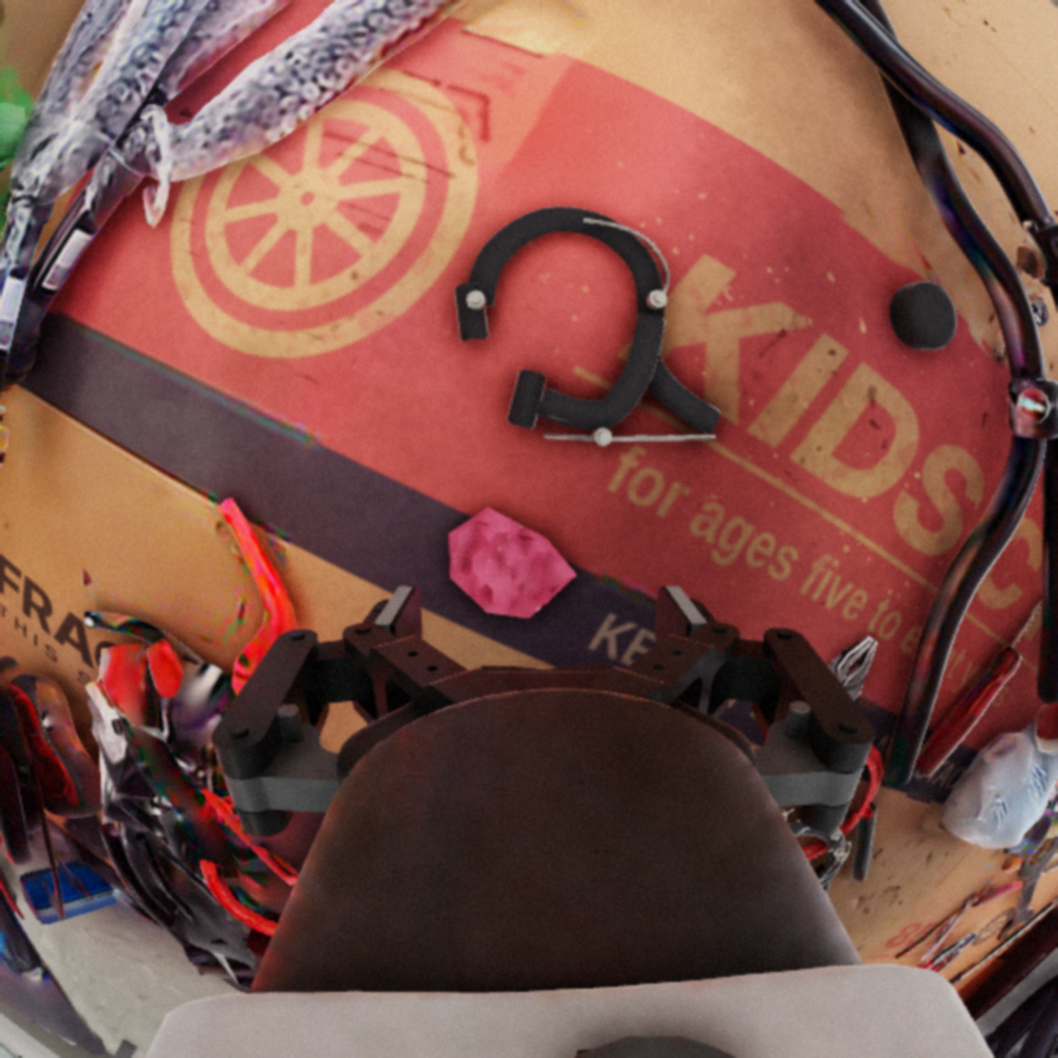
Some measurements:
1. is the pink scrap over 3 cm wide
yes
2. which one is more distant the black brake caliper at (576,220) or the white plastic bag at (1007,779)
the white plastic bag
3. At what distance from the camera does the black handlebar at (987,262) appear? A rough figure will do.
about 18 cm
